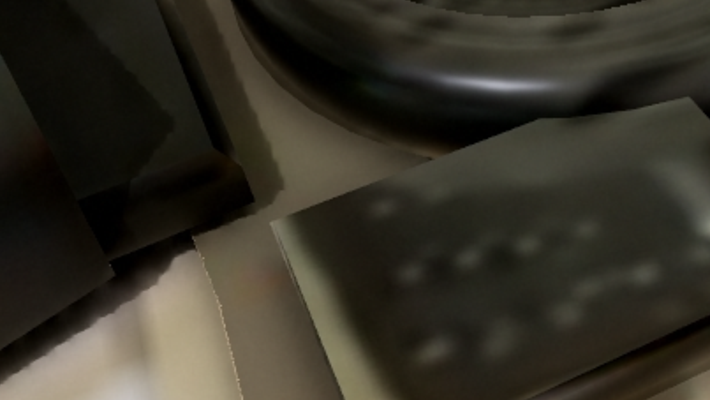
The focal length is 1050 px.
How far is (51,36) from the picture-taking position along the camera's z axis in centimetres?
17.6

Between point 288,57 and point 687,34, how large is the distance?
0.06 m

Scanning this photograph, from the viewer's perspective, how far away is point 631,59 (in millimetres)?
150

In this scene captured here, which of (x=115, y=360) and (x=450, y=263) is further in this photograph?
(x=115, y=360)

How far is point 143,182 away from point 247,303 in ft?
0.08

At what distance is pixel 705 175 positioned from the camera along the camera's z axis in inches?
5.52

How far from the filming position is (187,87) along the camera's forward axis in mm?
164

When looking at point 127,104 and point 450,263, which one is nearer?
point 450,263

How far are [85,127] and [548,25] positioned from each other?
0.07 m

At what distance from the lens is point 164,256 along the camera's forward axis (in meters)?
0.17

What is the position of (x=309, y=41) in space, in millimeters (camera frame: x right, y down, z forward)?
(-7, -25, 168)

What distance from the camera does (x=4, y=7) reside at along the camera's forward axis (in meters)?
0.18

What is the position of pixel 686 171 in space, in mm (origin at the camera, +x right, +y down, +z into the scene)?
(45, -4, 141)

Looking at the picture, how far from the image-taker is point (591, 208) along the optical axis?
140 mm

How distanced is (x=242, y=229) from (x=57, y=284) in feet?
0.09

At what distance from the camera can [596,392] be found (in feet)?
0.42

